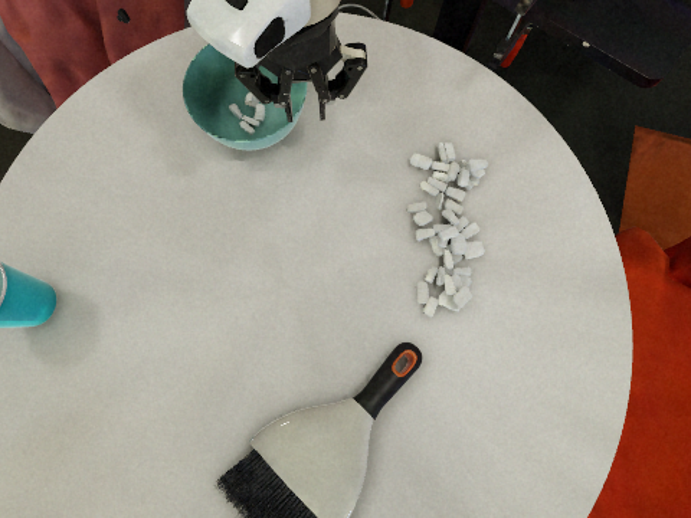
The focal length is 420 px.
What distance is the point at 161,304 from the camera at, in centimetres? No need to be exact. Return JSON.
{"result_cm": 56}
Compare the depth of the white brush @ 301,479 and the point at 651,166. Which is farther? Return JSON.
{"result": "point at 651,166"}
Which is closer: the point at 474,56, the point at 402,481? Return JSON.
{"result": "point at 402,481"}
